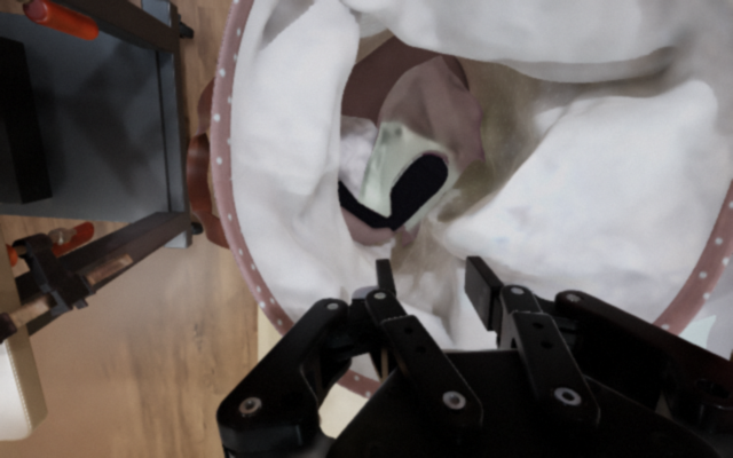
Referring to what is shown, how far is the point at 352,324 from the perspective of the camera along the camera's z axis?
11.8 cm

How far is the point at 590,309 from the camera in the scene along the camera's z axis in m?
0.11

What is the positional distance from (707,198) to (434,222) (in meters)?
0.24

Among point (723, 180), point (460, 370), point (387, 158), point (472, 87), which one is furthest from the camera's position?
point (472, 87)

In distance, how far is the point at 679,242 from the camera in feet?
0.79

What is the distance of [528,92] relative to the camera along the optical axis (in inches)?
15.28

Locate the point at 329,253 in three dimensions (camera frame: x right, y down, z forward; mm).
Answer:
(-37, 24, 312)

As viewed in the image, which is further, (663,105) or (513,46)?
(513,46)

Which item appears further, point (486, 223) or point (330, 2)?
point (486, 223)

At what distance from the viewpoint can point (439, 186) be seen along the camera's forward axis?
526 millimetres

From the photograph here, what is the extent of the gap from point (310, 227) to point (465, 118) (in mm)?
322

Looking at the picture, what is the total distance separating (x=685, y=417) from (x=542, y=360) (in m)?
0.04

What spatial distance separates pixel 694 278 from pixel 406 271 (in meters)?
0.31

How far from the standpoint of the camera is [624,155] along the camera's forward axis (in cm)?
25.1

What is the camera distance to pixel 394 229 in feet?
1.78

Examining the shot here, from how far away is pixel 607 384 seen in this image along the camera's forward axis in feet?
0.35

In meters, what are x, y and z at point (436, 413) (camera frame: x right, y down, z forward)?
(0.015, 0.040, 0.068)
